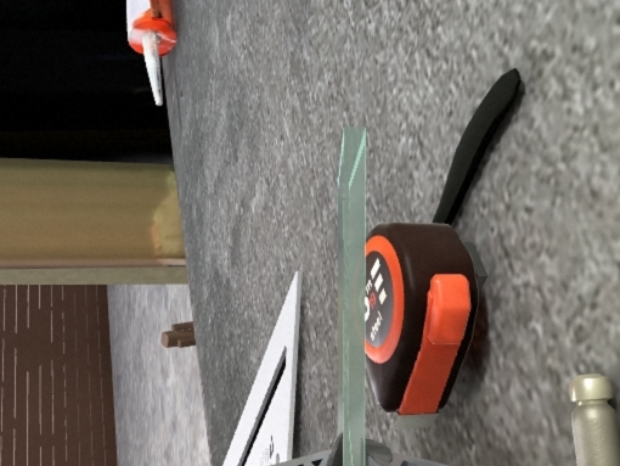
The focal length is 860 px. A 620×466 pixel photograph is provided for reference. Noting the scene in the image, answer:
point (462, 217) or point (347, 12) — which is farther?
point (347, 12)

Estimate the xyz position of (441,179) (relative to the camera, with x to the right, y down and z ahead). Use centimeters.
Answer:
(5.7, -2.3, 36.8)

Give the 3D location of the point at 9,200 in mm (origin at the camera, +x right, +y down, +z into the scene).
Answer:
(-669, -73, 1927)

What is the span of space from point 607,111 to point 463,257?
0.083 metres

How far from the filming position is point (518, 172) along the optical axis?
1.018 feet

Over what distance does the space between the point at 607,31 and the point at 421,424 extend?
0.166 metres

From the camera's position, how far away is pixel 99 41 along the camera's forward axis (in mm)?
1880

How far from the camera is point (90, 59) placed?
6.251 ft

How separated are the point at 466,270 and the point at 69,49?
5.613ft

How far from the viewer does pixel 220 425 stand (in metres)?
0.771

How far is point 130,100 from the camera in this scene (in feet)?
6.616

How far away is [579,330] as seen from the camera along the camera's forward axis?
274 mm

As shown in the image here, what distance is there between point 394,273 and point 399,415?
2.28 inches

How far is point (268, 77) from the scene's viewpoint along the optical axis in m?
0.636

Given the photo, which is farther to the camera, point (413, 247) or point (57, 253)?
point (57, 253)

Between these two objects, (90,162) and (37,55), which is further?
(90,162)

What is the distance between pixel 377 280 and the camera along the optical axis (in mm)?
334
